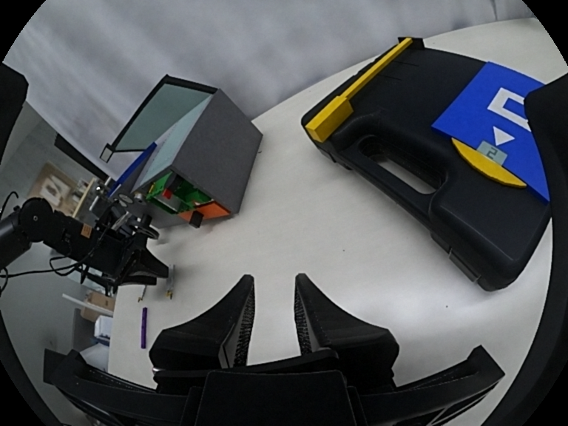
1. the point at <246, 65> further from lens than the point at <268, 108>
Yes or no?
No
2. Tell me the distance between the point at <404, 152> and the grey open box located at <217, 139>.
247 mm
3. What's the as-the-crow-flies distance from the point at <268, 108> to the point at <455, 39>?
439 mm
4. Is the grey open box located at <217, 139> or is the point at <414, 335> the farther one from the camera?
The grey open box located at <217, 139>
